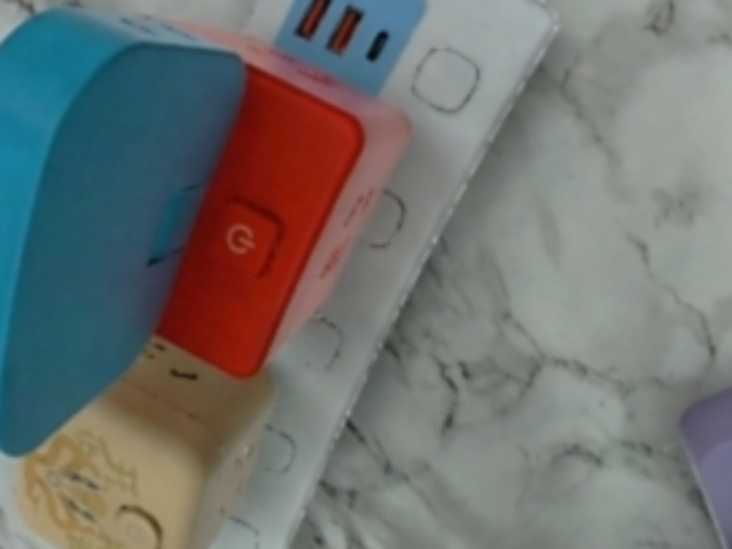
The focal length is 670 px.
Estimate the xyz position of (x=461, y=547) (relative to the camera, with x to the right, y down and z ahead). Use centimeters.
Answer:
(3.5, 10.6, 24.6)

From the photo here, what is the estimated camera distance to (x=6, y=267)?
7.9cm

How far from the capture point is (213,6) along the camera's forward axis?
21.3 cm

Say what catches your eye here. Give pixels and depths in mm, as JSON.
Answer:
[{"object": "red cube plug", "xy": [281, 200], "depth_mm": 130}, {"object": "blue plug", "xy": [28, 270], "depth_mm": 81}]

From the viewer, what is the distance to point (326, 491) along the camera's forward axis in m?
0.251

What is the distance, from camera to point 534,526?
237 millimetres

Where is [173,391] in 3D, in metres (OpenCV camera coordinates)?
(-0.051, 0.028, 0.172)

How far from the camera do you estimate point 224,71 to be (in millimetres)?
109

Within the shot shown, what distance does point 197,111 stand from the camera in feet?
0.355

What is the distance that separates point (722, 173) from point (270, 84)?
0.144m

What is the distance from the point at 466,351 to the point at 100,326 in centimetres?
14.0

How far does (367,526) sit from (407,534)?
0.054 ft

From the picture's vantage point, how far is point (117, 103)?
0.083 m

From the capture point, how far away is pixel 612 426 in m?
0.220

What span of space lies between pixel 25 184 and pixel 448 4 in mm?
126
